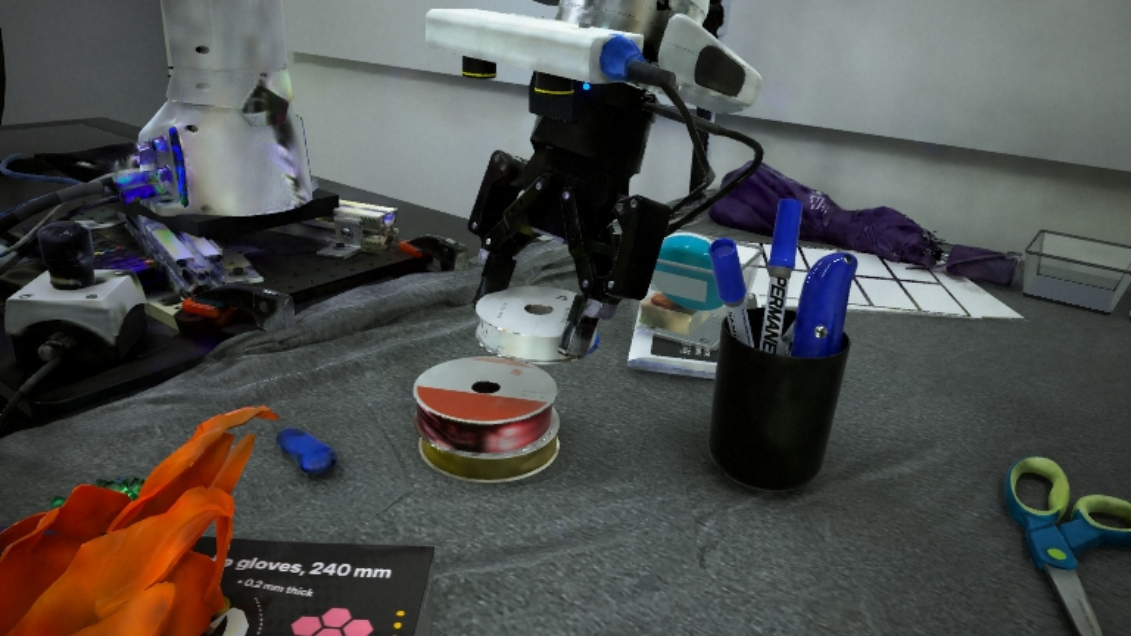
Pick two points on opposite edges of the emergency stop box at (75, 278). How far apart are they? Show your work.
Actual size ≈ 11.2 cm
Edges: (75, 222), (75, 361)
Apparent size = 361 - 222 = 139 px
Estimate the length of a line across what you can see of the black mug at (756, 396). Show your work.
Actual size ≈ 7.8 cm
Edges: (714, 387), (834, 415)
Apparent size = √((834 - 714)² + (415 - 387)²) = 123 px
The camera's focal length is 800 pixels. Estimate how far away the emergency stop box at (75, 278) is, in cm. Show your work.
Distance = focal length · actual size / apparent size = 800 · 11.2 / 139 = 64.5 cm
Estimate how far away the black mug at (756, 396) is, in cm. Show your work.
Distance = focal length · actual size / apparent size = 800 · 7.8 / 123 = 50.7 cm
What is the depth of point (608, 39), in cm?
37.9
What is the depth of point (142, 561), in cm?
30.2
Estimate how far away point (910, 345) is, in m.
0.78
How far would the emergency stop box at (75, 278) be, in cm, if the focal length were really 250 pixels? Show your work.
Distance = focal length · actual size / apparent size = 250 · 11.2 / 139 = 20.1 cm
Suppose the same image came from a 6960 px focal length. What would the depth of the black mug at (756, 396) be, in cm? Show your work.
Distance = focal length · actual size / apparent size = 6960 · 7.8 / 123 = 441.4 cm
